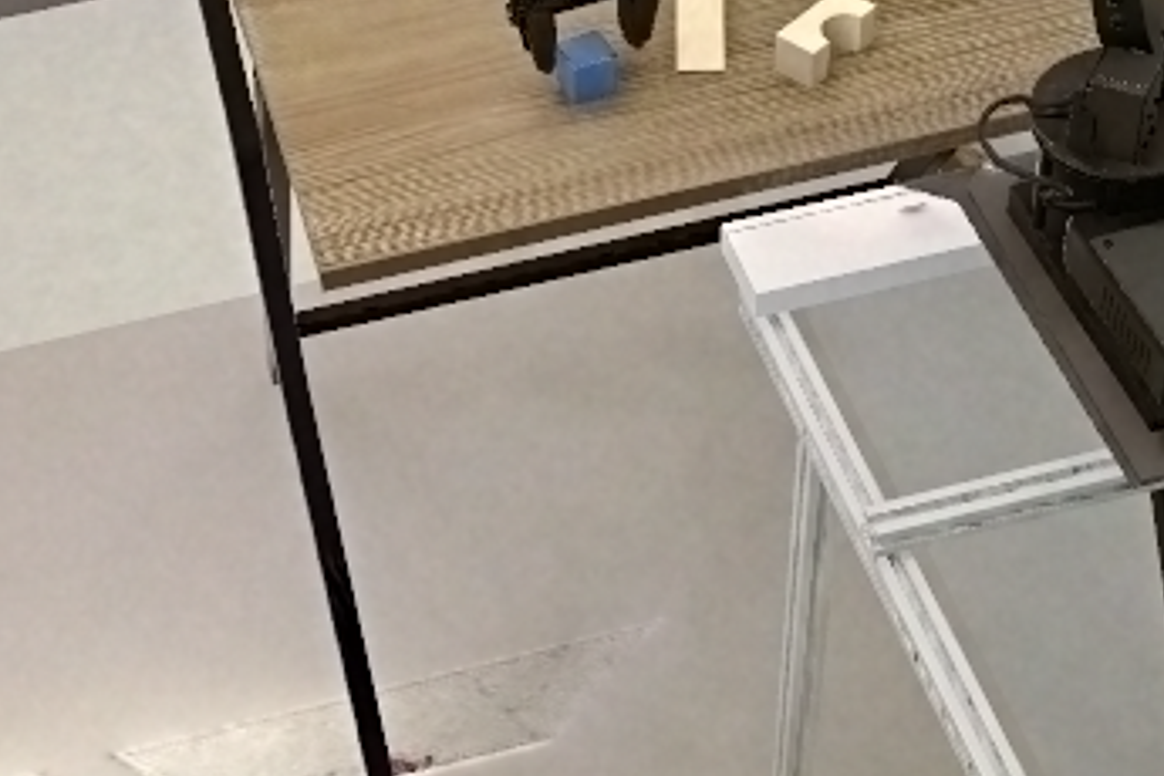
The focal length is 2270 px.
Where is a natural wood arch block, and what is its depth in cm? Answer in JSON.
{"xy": [811, 48], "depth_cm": 137.5}
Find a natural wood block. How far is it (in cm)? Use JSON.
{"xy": [696, 55], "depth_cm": 141.7}
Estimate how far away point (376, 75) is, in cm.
144.0
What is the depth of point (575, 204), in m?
1.34
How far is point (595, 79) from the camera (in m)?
1.39
